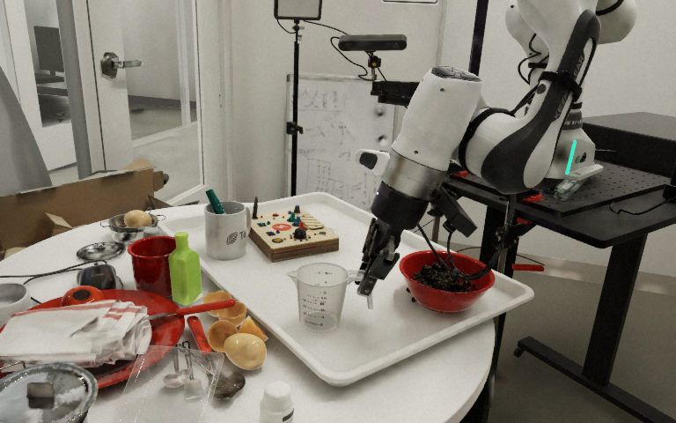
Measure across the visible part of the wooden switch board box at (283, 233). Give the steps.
Actual span ≈ 15.8 cm
Edge pixels: (251, 239), (325, 226)
Span in the image = √((325 - 251)² + (239 - 226)²) = 75 px
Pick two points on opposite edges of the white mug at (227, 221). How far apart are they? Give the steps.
Actual span ≈ 12.5 cm
Edge pixels: (227, 200), (227, 260)
Span in the image = 260 - 200 = 60 px
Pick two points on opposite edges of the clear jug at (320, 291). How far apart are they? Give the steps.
Actual span ≈ 11.1 cm
Edge pixels: (312, 331), (327, 262)
Span in the image = √((327 - 312)² + (331 - 262)²) = 71 px
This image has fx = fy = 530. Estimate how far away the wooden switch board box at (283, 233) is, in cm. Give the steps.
Distance from the camera = focal length × actual span / span in the image = 530 × 15.8 / 75 = 111.7 cm
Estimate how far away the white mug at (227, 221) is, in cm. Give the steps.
Distance from the camera = focal length × actual span / span in the image = 530 × 12.5 / 60 = 110.4 cm
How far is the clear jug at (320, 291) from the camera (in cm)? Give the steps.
Distance from the camera = focal length × actual span / span in the image = 530 × 11.1 / 71 = 82.9 cm
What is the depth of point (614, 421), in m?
1.724
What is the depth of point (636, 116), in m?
1.677
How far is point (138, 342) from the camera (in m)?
0.738
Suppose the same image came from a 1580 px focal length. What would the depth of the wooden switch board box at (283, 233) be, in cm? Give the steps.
Distance from the camera = focal length × actual span / span in the image = 1580 × 15.8 / 75 = 332.9 cm
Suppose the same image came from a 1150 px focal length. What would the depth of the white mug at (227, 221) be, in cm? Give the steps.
Distance from the camera = focal length × actual span / span in the image = 1150 × 12.5 / 60 = 239.6 cm
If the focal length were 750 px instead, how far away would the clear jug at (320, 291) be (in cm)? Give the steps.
Distance from the camera = focal length × actual span / span in the image = 750 × 11.1 / 71 = 117.3 cm
